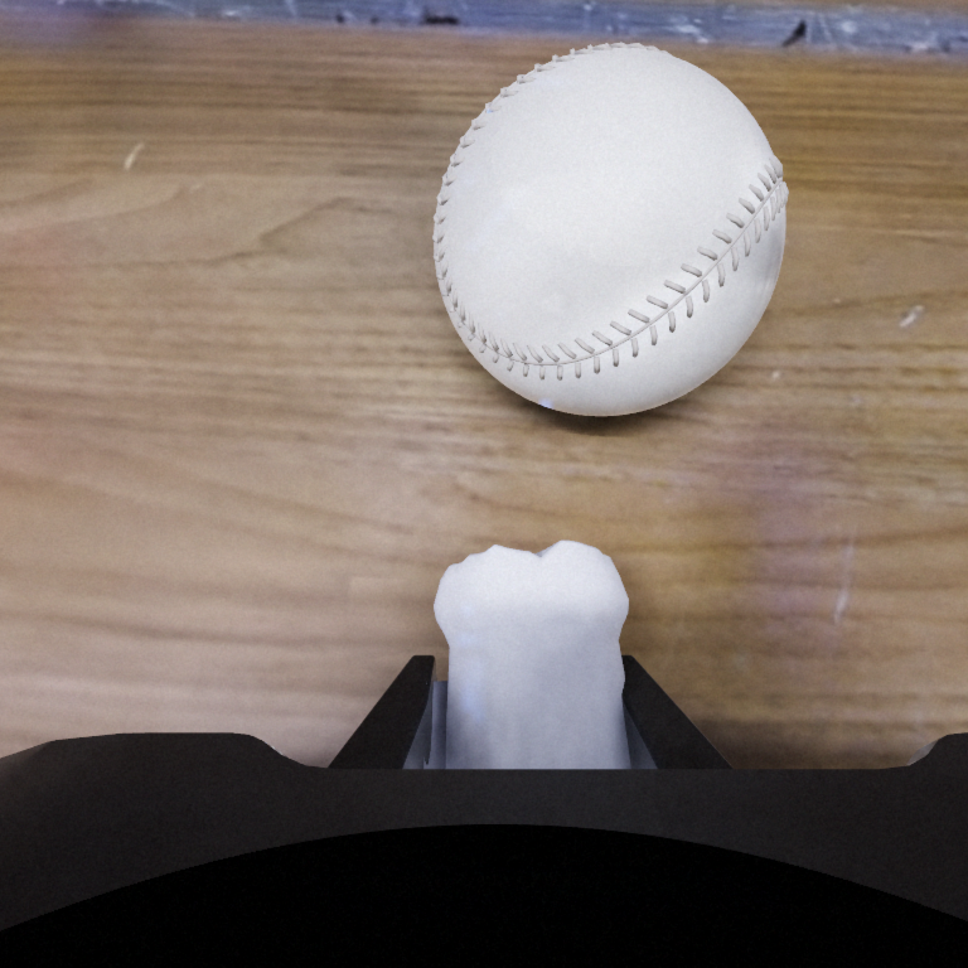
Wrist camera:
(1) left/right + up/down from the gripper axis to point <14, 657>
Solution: 11.3 cm to the left / 1.7 cm down
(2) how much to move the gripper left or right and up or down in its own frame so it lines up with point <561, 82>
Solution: 0.8 cm to the right / 9.8 cm up
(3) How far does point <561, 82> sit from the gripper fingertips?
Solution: about 10.7 cm
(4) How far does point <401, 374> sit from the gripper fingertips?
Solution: about 8.8 cm
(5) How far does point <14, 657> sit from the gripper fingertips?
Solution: about 11.7 cm
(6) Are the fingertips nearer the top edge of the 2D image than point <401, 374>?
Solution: no
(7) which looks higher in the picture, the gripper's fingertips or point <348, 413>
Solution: point <348, 413>
